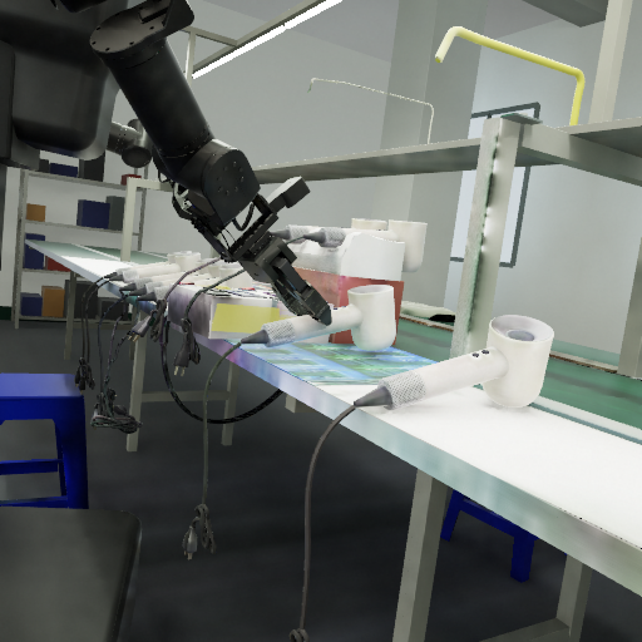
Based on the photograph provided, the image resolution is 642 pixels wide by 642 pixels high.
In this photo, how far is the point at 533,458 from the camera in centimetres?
59.4

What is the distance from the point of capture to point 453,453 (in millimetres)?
579

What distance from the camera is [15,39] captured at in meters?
0.986

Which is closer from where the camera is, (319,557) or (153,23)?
(153,23)

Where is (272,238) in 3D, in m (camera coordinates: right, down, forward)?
(-0.074, -0.125, 0.934)

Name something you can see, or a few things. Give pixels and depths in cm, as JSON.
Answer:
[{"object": "grey metal post", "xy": [467, 342], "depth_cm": 98.4}, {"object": "white hair dryer", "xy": [523, 347], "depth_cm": 74.8}]

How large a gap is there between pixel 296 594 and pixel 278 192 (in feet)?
4.302

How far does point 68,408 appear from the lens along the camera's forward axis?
1.830 meters

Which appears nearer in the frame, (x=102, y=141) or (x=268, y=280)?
(x=268, y=280)

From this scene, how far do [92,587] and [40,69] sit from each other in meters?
0.936

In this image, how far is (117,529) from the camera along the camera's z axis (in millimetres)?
1402

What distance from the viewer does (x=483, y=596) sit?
1.914m

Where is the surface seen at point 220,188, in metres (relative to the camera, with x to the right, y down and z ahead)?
(-0.130, -0.170, 0.788)

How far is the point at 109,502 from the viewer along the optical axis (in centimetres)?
224.3

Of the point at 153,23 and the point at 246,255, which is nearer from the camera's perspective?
the point at 153,23

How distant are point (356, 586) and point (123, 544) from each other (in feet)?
2.729

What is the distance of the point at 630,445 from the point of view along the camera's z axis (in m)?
0.687

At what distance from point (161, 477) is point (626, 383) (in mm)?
1921
